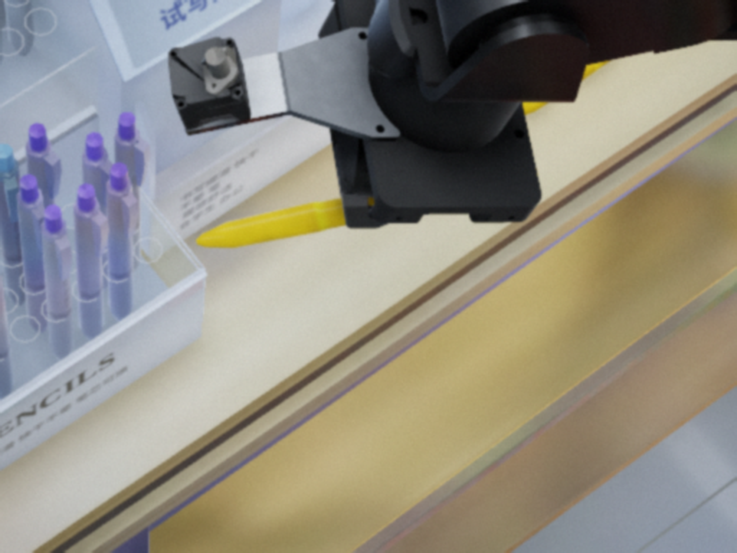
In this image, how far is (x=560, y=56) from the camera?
91.9cm

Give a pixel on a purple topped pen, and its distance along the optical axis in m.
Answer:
(61,255), 1.054 m

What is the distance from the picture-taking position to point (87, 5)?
3.436 feet

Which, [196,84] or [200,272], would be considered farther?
[200,272]

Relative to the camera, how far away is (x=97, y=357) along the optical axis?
1.127 metres

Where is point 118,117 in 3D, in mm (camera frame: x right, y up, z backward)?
(-104, 66, -1102)

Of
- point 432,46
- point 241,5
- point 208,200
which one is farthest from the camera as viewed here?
point 208,200

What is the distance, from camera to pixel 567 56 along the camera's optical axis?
0.920 meters

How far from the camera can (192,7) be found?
107.4cm

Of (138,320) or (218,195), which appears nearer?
(138,320)

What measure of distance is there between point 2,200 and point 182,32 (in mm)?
100

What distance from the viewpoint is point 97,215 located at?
1057mm

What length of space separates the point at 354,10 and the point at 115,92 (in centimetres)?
12.8

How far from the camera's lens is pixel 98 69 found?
1085 mm

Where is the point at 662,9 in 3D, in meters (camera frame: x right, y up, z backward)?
(0.102, 0.092, -0.918)

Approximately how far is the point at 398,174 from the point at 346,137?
1.45 inches

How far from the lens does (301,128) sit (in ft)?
3.945

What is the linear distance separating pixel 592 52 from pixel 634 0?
0.114 feet
